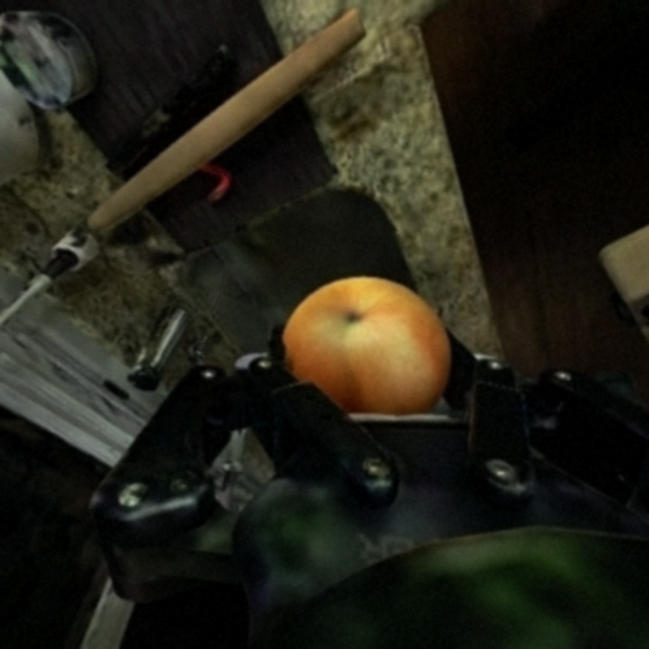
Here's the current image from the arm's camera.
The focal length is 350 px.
What's the remaining forward stroke to the wooden rolling pin at pixel (240, 117) in millimeters? About 309 millimetres.
Before grasping the wooden rolling pin at pixel (240, 117), what lateral and vertical alignment move is needed in millimeters? Left by 87 millimetres, up by 135 millimetres.
